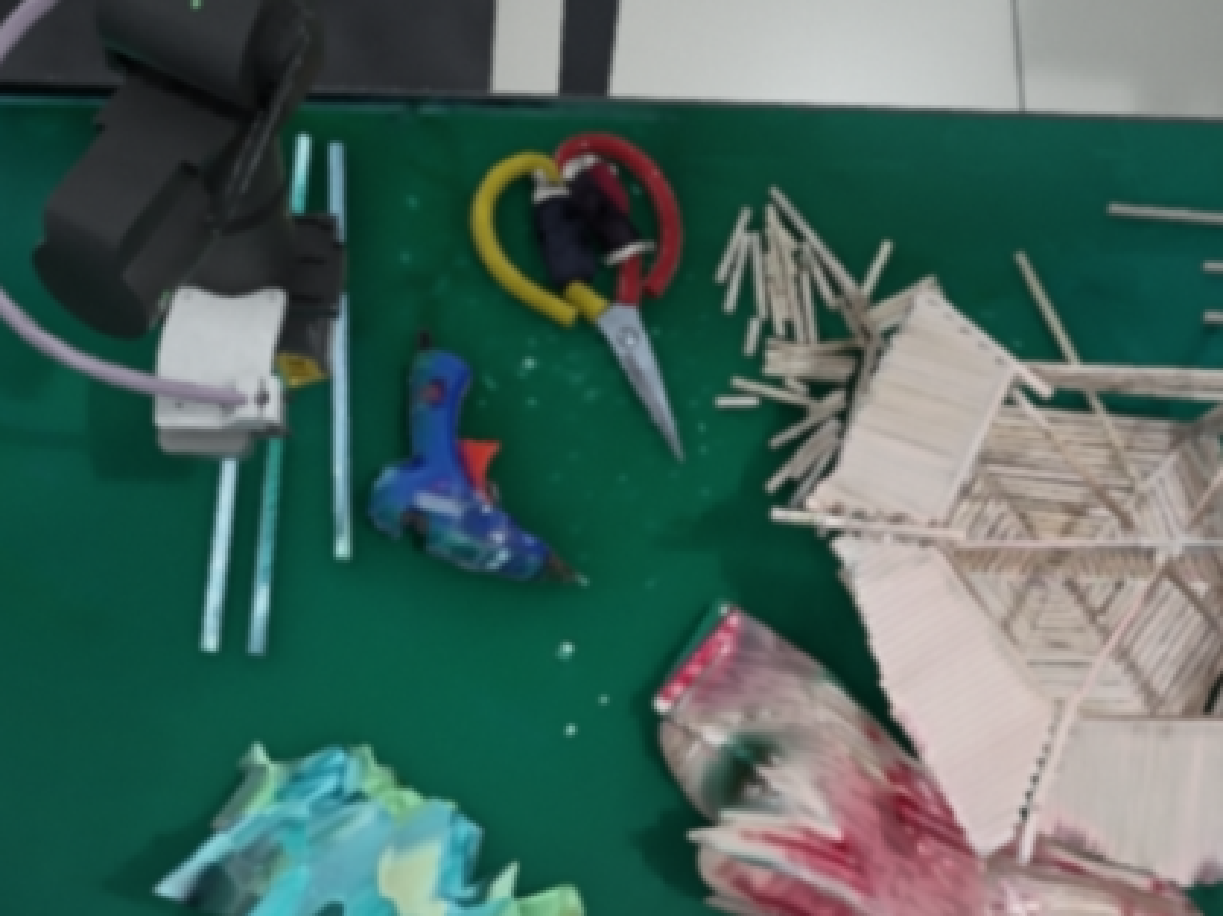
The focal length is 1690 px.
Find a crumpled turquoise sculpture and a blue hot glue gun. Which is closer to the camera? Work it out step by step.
Crumpled turquoise sculpture: at (377, 899), depth ≈ 76.8 cm
Blue hot glue gun: at (445, 509), depth ≈ 86.3 cm
Depths: 76.8 < 86.3
Closer to the camera: crumpled turquoise sculpture
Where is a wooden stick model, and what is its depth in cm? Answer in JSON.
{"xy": [979, 701], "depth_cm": 73.8}
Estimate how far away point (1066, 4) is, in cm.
183.5
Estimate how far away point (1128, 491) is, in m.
0.876
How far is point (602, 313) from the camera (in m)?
0.916
